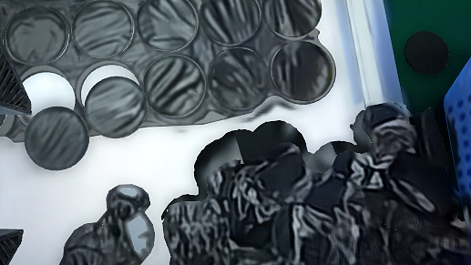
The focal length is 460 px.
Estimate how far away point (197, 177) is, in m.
0.286
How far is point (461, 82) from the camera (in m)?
0.266
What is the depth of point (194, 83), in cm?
29.3
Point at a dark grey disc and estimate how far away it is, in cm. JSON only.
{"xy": [44, 143], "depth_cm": 28.3}
